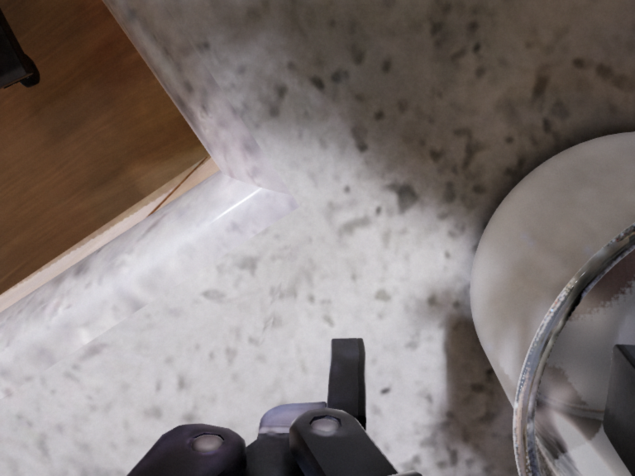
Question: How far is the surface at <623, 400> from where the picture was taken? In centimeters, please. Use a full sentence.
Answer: Relative to the camera, the surface at <623, 400> sits at a depth of 15.2 cm.

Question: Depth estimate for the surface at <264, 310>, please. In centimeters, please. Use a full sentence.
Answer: The surface at <264, 310> sits 22.7 cm from the camera.

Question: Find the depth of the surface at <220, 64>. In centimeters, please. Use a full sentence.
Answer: The distance between the lens and the surface at <220, 64> is 20.6 cm.

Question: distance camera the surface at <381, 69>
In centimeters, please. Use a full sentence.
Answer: From the viewpoint of this photo, the surface at <381, 69> is 20.6 cm away.

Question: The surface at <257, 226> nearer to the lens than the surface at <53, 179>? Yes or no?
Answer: Yes

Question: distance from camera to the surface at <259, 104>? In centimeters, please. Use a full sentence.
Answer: From where the picture was taken, the surface at <259, 104> is about 20.9 cm away.

